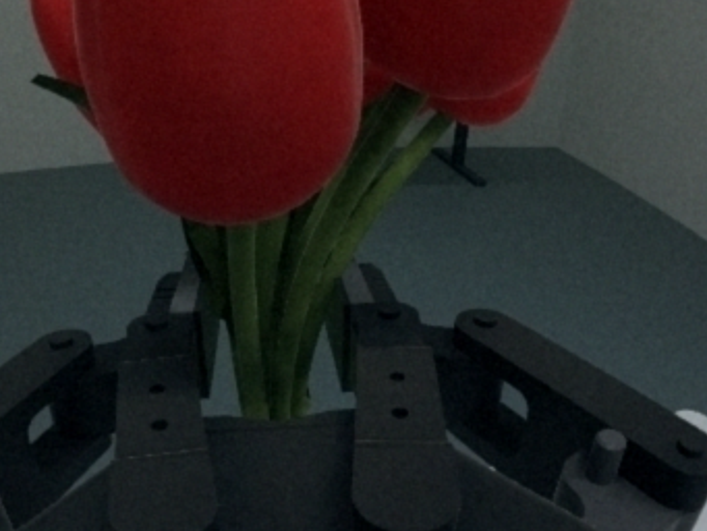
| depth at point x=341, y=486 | 7.4 cm. |
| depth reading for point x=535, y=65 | 7.5 cm. |
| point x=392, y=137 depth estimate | 9.3 cm. |
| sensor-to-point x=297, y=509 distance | 7.0 cm. |
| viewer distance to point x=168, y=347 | 10.4 cm. |
